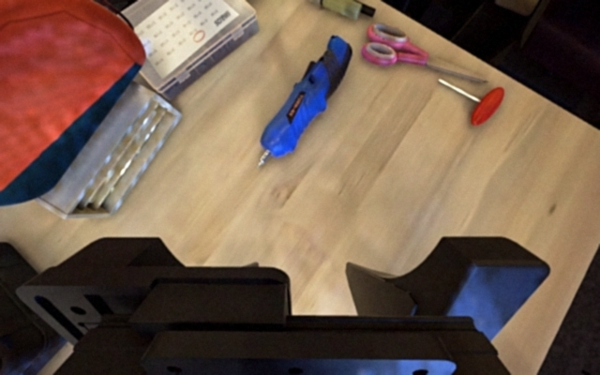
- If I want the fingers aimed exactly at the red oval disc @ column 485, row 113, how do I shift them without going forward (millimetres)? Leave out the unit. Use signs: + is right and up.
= [274, 109]
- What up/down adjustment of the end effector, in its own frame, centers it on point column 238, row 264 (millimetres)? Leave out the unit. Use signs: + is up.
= -83
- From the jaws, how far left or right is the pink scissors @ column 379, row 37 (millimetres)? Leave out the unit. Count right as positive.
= 123
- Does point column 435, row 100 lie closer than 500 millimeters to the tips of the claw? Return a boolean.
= true
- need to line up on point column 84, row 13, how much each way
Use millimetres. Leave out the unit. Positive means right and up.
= [-213, 204]
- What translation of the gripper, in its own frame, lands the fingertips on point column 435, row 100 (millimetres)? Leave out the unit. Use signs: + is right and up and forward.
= [214, 126, 218]
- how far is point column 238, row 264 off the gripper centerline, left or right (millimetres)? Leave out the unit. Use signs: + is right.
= -91
